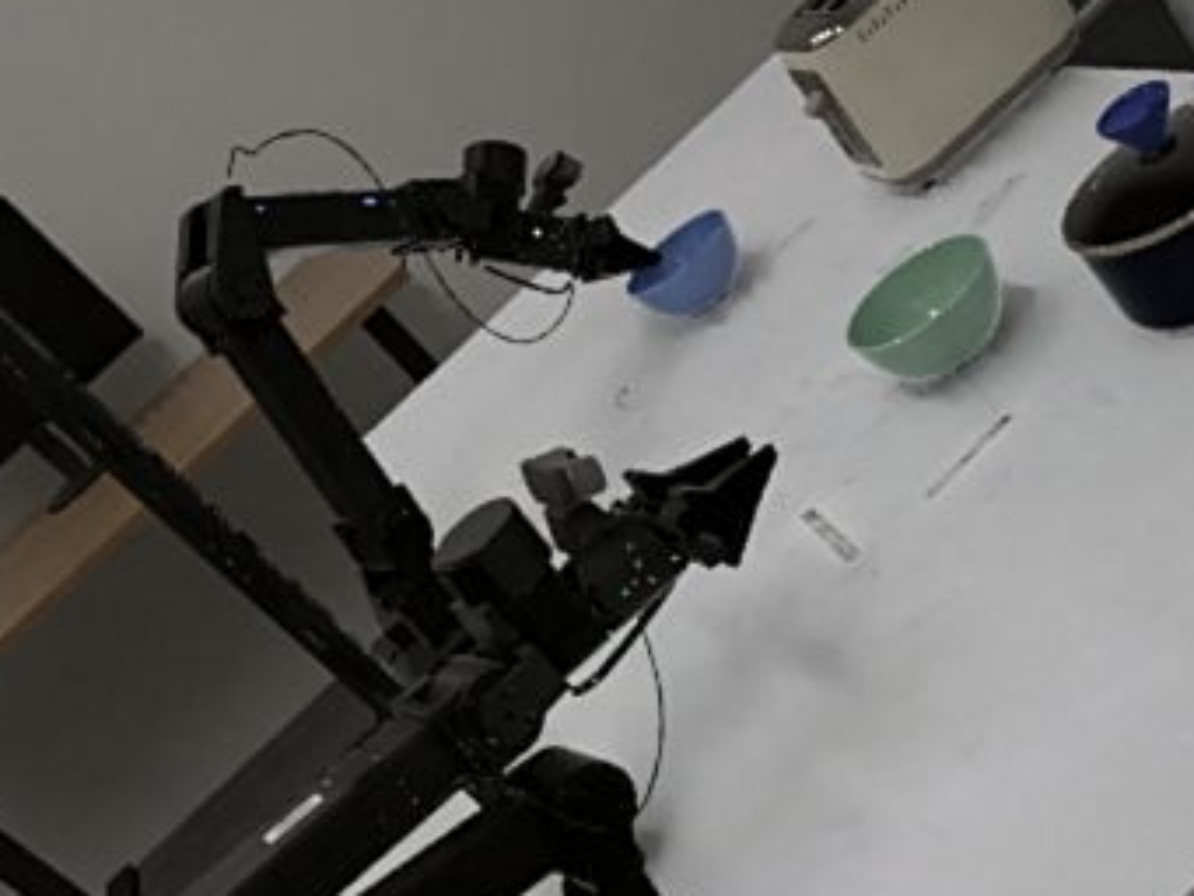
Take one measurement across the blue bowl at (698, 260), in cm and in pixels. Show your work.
Actual size ≈ 11.3 cm
Edge pixels: (651, 311), (731, 231)
Size in the image = √((731 - 651)² + (311 - 231)²) = 113 px
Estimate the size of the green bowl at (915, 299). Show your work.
Actual size ≈ 11.8 cm
Edge pixels: (879, 368), (992, 255)
Size in the image = √((992 - 879)² + (368 - 255)²) = 160 px
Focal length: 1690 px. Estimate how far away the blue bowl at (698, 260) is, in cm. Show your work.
Depth = focal length × actual size / size in the image = 1690 × 11.3 / 113 = 169.0 cm
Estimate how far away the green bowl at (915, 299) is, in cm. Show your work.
Depth = focal length × actual size / size in the image = 1690 × 11.8 / 160 = 124.6 cm
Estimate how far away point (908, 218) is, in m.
1.58
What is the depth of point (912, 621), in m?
1.11
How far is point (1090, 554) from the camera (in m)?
1.04
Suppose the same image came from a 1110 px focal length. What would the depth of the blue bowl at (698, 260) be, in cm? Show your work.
Depth = focal length × actual size / size in the image = 1110 × 11.3 / 113 = 111.0 cm
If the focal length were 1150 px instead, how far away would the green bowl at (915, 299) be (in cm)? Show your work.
Depth = focal length × actual size / size in the image = 1150 × 11.8 / 160 = 84.8 cm
